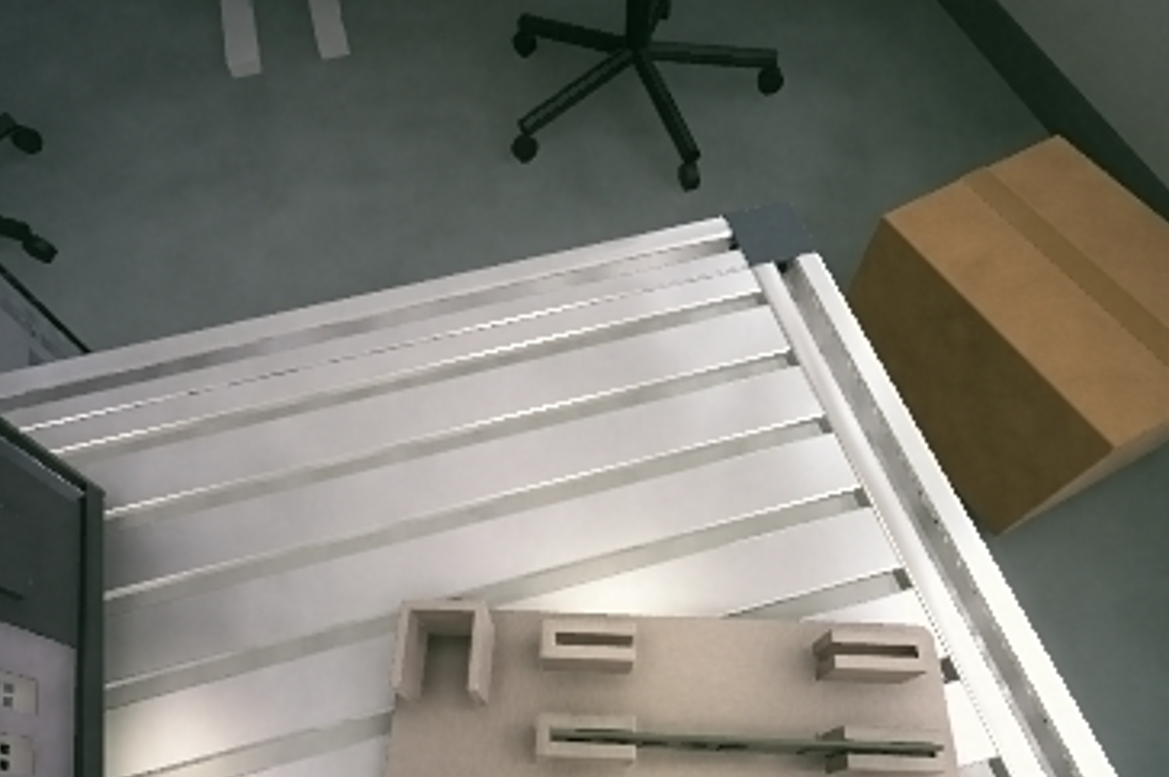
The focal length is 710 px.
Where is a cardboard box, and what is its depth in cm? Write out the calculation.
Location: (1029, 293)
Edge pixels: (989, 167), (1152, 452)
Apparent span = √((1152 − 989)² + (452 − 167)²) = 328 px
Physical span ≈ 49.4 cm
Distance = focal length × physical span ÷ apparent span = 710 × 49.4 ÷ 328 = 106.9 cm
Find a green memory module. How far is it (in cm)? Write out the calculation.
Location: (692, 740)
Edge pixels: (552, 736), (930, 752)
Apparent span = √((930 − 552)² + (752 − 736)²) = 378 px
Physical span ≈ 13.3 cm
Distance = focal length × physical span ÷ apparent span = 710 × 13.3 ÷ 378 = 25.0 cm
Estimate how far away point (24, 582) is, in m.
0.250
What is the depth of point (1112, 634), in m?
1.086
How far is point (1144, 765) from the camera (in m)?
1.006
